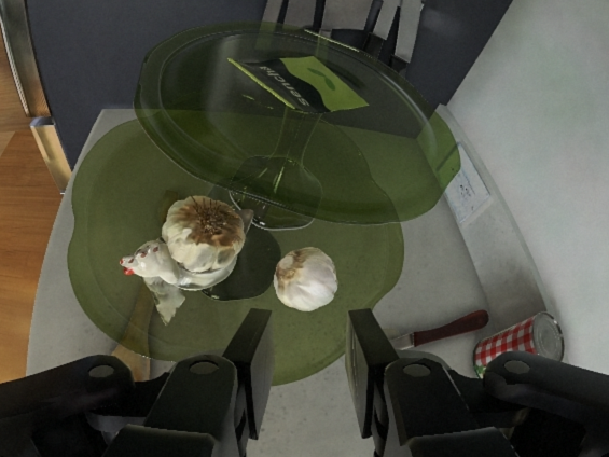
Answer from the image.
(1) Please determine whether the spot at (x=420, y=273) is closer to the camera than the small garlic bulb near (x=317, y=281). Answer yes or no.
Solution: No
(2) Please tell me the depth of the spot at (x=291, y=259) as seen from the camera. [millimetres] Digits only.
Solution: 204
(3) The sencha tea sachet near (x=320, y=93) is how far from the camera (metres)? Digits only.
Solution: 0.172
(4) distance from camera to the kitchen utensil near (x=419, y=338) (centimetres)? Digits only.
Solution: 34.8
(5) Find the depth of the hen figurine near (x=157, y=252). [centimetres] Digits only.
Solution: 16.1
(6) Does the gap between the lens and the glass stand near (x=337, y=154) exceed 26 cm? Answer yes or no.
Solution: No
